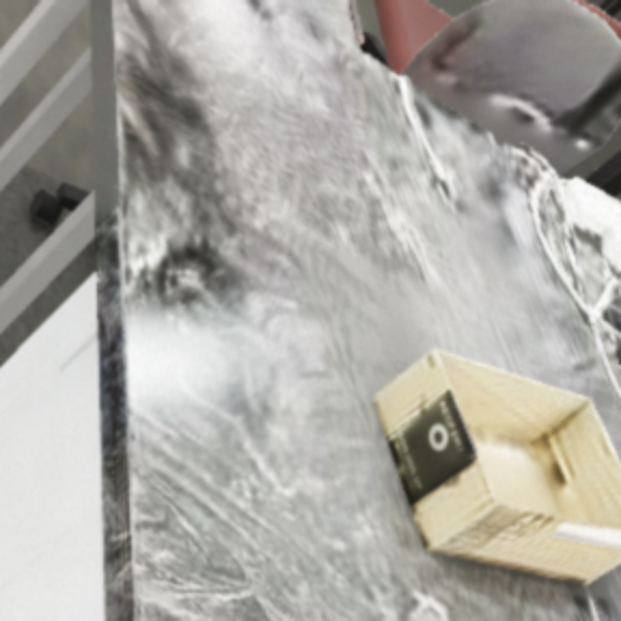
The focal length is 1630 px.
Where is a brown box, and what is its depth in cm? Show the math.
Location: (475, 430)
Edges: (452, 354), (555, 577)
Apparent span = sqrt((555 - 452)^2 + (577 - 354)^2) = 246 px
Physical span ≈ 23.2 cm
Distance from the camera = focal length * physical span / apparent span = 1630 * 23.2 / 246 = 153.7 cm
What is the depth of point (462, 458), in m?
1.42
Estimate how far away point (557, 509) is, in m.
1.60
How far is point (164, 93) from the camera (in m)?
1.62
